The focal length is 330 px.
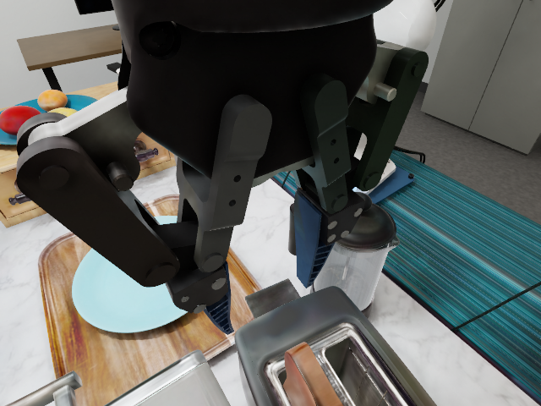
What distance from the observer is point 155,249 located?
0.10m

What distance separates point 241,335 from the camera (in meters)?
0.32

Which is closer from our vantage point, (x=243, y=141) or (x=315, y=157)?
(x=243, y=141)

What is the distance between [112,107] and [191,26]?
0.104 feet

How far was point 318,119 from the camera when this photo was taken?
3.91 inches

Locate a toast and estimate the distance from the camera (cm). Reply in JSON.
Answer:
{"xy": [301, 373], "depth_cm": 22.1}

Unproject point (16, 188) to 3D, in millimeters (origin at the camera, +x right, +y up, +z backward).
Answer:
(-526, 31, -674)

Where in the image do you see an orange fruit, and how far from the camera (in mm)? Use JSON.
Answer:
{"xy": [58, 100], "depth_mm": 798}

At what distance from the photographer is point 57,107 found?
0.80 meters

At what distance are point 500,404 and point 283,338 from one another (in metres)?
0.34

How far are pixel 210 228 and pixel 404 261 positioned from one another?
604mm

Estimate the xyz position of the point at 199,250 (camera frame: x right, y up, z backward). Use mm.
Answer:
(-26, -17, -117)

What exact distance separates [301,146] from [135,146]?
2.448ft

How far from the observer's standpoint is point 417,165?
880 mm

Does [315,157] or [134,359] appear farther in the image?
[134,359]

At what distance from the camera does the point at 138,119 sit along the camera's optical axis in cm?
8.2

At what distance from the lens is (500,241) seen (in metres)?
0.67

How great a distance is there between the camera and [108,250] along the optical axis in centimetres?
9.5
